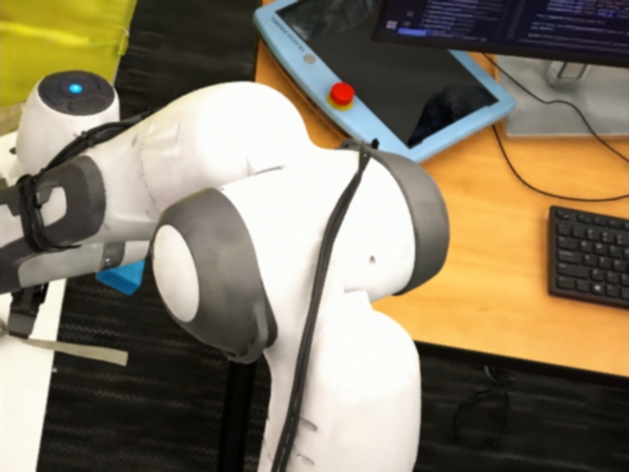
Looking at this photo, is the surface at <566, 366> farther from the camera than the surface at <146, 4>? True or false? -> false
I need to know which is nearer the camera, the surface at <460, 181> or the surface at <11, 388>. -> surface at <11, 388>
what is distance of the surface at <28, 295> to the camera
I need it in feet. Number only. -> 5.8
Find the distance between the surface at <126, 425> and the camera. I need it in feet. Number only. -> 9.1
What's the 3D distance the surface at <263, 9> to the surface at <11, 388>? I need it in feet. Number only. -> 2.1
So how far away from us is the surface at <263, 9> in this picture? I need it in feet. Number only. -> 7.5
